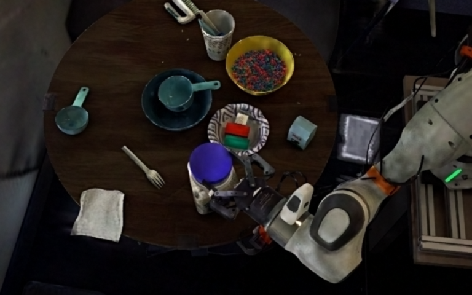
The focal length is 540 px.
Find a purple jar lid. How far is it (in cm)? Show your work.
Location: (203, 161)
Edges: (189, 163), (232, 163)
Apparent span = 232 - 189 = 43 px
Actual span ≈ 9.1 cm
Distance = focal length · actual span / apparent span = 540 · 9.1 / 43 = 114.3 cm
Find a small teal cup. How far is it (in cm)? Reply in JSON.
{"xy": [67, 120], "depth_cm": 139.8}
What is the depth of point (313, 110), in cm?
142.4
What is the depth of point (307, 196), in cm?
106.0
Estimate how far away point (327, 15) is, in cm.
246.2
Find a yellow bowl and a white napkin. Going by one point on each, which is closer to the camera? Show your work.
Yellow bowl: at (247, 47), depth ≈ 145.6 cm
White napkin: at (104, 209), depth ≈ 129.4 cm
Comparison: 129.4 < 145.6
Closer: white napkin
